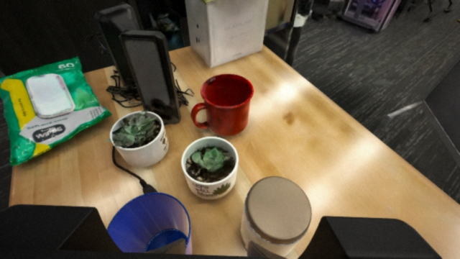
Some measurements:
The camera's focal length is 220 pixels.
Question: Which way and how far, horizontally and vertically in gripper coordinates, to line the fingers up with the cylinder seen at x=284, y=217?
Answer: In the gripper's frame, pointing the fingers straight at the cylinder seen at x=284, y=217 calls for a shift of 64 millimeters to the right and 39 millimeters down.

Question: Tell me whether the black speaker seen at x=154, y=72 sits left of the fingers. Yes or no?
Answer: Yes.

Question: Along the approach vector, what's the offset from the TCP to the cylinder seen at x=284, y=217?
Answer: The gripper's remaining advance to be level with the cylinder seen at x=284, y=217 is 64 millimeters.

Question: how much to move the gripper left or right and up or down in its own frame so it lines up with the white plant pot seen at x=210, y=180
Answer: The sideways and vertical offset from the gripper's axis to the white plant pot seen at x=210, y=180 is 19 millimeters to the left and 60 millimeters down.

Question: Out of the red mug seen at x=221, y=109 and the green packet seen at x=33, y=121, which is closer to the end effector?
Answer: Between the green packet seen at x=33, y=121 and the red mug seen at x=221, y=109, the end-of-arm tool is nearest to the red mug.

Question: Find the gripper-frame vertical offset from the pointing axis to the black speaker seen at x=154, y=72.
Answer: The up/down move of the end effector in its own frame that lines it up with the black speaker seen at x=154, y=72 is 74 millimeters up.

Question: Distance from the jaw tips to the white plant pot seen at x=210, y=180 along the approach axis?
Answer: The forward offset of the white plant pot seen at x=210, y=180 from the gripper's fingertips along the gripper's axis is 154 millimeters.

